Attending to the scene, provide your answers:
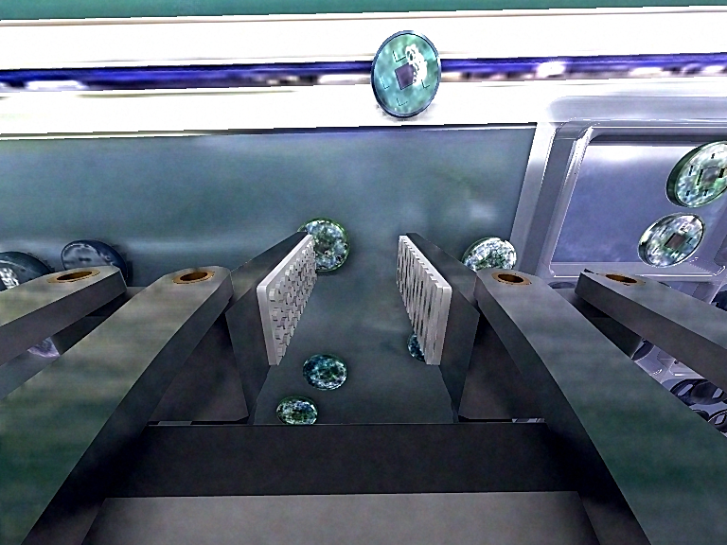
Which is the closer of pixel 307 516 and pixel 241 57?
pixel 307 516

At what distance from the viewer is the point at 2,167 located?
110mm

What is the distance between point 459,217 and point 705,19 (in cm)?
11.6

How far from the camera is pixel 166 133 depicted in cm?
10.6

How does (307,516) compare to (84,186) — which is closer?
(307,516)

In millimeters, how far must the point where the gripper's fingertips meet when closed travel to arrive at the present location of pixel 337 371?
87

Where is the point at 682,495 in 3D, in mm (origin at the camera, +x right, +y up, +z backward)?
(17, -12, -13)

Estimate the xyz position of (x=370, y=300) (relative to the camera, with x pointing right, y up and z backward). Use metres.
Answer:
(0.004, -0.017, -0.139)

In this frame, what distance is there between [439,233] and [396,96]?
0.213 ft

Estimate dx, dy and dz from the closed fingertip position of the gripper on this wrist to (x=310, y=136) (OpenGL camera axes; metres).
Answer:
(-0.022, 0.057, -0.005)

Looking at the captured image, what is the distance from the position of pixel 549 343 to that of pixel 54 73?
0.639ft

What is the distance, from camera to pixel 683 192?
0.111 metres

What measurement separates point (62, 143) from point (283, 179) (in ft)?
0.328

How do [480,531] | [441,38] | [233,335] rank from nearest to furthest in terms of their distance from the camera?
[480,531] → [233,335] → [441,38]

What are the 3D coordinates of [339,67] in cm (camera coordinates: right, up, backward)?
(-1.0, 8.9, -10.1)

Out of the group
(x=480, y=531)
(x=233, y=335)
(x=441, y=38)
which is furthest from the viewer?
(x=441, y=38)

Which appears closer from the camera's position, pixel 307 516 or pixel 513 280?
pixel 307 516

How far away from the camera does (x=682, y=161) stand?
0.353 ft

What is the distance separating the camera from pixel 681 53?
9.8cm

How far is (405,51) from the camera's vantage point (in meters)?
0.092

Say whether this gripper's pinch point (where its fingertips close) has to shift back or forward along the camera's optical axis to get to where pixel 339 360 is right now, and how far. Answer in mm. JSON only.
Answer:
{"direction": "forward", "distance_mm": 46}

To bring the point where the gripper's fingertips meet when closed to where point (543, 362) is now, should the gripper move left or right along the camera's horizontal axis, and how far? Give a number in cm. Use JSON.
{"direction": "right", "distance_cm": 2.0}

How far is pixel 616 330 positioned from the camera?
40 mm

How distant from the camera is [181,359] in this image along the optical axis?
2.6 centimetres

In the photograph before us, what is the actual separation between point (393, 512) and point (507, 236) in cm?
13.8

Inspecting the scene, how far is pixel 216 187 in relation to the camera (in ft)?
0.378

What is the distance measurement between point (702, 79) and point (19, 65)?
287 mm
